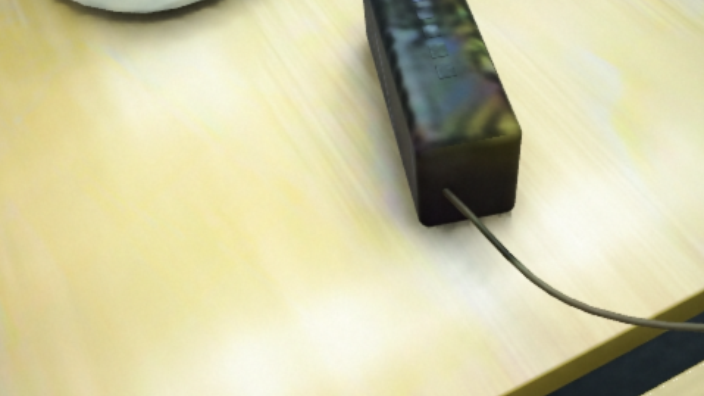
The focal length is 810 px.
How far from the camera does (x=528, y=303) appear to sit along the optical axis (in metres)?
0.46

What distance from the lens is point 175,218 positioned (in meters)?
0.52

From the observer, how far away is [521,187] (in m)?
0.51

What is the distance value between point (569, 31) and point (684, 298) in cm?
22.5

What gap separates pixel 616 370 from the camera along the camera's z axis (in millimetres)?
1210

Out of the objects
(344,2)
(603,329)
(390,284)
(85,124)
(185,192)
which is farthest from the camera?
(344,2)

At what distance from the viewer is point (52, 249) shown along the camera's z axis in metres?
0.51

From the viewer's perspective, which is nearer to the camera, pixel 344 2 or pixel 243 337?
pixel 243 337

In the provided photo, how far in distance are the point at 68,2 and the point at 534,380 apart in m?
0.49

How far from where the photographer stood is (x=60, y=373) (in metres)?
0.45

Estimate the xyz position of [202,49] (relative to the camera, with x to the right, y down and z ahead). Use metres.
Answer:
(-0.115, -0.114, 0.616)

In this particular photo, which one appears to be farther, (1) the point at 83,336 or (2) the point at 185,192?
(2) the point at 185,192

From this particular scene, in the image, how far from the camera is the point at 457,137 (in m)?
0.44

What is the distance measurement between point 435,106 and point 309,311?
0.446 ft

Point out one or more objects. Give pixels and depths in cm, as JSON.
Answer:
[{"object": "black power adapter", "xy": [465, 121], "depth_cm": 44.4}, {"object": "cable", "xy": [609, 317], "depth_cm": 40.0}]

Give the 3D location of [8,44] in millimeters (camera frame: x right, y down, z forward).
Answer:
(-277, -123, 642)

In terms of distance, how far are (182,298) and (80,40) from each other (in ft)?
0.89

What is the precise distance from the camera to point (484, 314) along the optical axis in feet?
1.49
